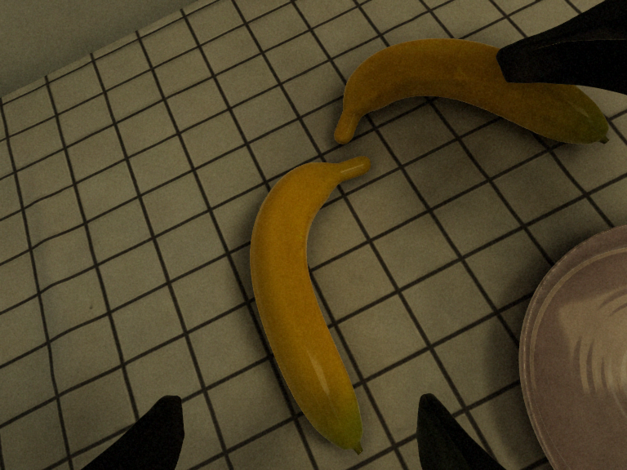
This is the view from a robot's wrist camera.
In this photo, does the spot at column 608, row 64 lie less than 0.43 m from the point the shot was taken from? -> yes
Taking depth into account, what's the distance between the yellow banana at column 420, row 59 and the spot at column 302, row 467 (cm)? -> 27.5 cm
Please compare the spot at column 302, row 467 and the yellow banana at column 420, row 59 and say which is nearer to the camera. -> the spot at column 302, row 467
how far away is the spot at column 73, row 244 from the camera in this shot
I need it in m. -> 0.285 m
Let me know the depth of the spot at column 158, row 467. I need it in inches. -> 4.9 in
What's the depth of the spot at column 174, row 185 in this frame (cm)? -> 29.1 cm
